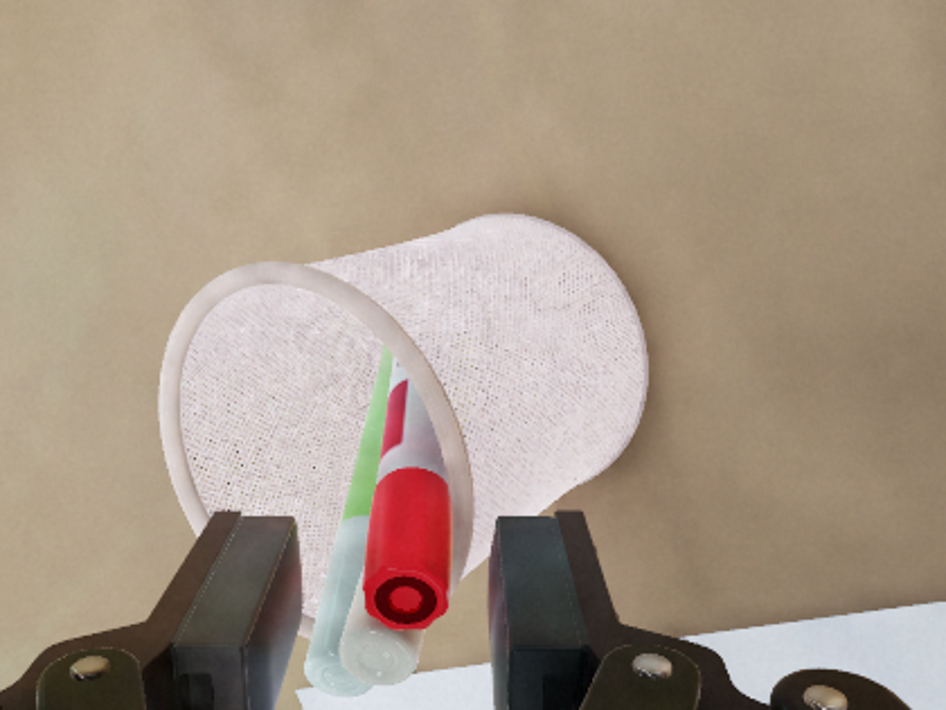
Along the hand's own axes, what displacement gets it to the pale pink pen cup located at <575, 415>? -> 0.039 m right, 0.010 m up and 0.060 m forward in the hand's frame.
How far is point <661, 104> from my fingertips? -> It measures 0.137 m.
